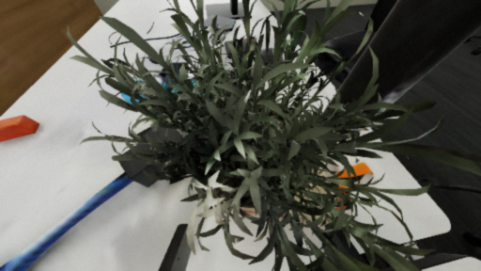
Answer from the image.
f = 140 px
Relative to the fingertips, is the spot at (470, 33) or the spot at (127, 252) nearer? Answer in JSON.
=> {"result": "spot at (127, 252)"}
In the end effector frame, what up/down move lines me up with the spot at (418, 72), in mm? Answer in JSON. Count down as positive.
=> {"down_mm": -101}
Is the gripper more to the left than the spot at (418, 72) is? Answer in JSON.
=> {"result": true}
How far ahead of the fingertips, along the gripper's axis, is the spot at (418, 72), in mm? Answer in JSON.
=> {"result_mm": 93}
